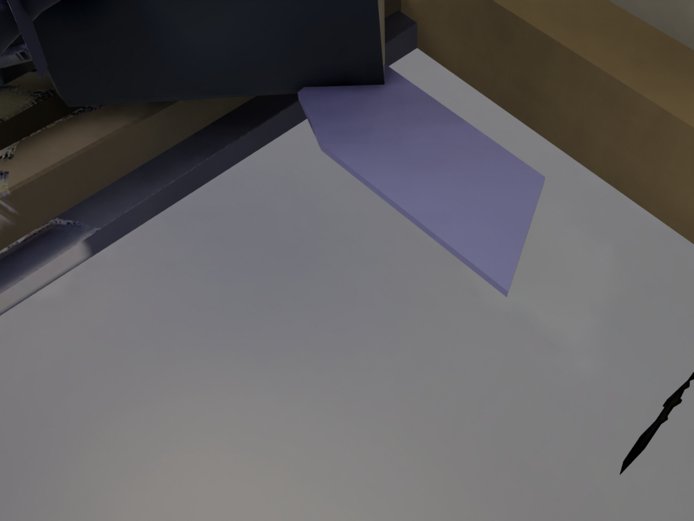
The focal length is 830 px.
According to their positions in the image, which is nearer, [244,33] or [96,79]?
[244,33]

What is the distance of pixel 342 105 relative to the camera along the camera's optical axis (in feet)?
1.188

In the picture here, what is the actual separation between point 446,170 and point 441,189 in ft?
0.034

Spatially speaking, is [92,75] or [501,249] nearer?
[501,249]

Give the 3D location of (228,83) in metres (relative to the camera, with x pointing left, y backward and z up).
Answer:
(0.053, -0.369, 0.079)

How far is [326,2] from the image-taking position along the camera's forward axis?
33.3cm

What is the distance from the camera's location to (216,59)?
0.358 metres

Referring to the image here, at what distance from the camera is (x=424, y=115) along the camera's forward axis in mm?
356

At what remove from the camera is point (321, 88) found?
1.209 feet

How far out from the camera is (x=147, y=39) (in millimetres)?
350

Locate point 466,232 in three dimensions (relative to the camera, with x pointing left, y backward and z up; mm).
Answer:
(-46, -319, 11)

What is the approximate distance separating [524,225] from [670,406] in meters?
0.085

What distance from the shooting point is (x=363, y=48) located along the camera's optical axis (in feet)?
1.152

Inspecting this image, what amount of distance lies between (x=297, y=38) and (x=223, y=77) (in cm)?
4.0

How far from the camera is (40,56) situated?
306 millimetres

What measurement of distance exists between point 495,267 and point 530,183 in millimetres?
44

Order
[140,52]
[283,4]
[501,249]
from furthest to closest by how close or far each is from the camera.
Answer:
[140,52] → [283,4] → [501,249]

